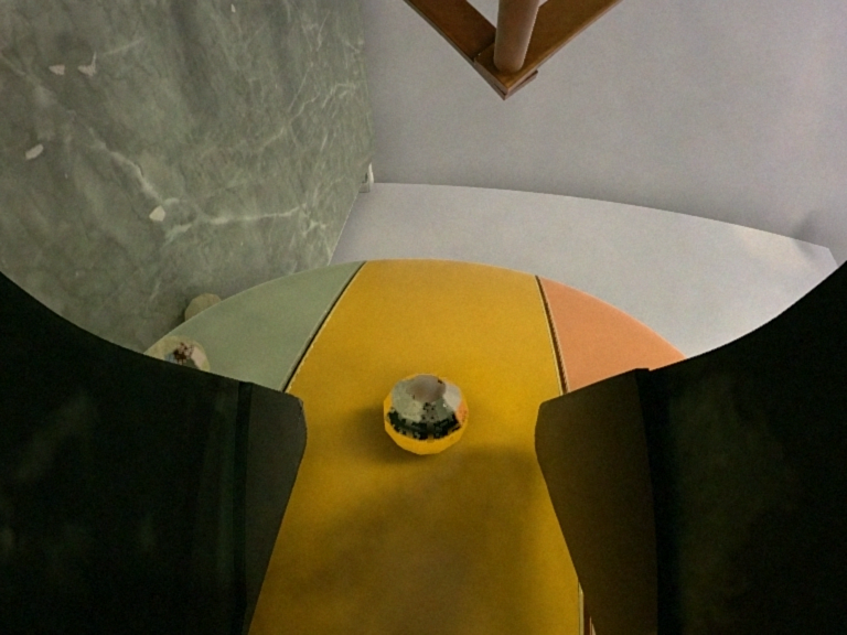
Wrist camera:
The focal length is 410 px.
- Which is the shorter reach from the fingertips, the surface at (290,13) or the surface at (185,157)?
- The surface at (185,157)
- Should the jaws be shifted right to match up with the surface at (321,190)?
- No
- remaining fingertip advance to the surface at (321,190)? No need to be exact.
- Approximately 31 centimeters
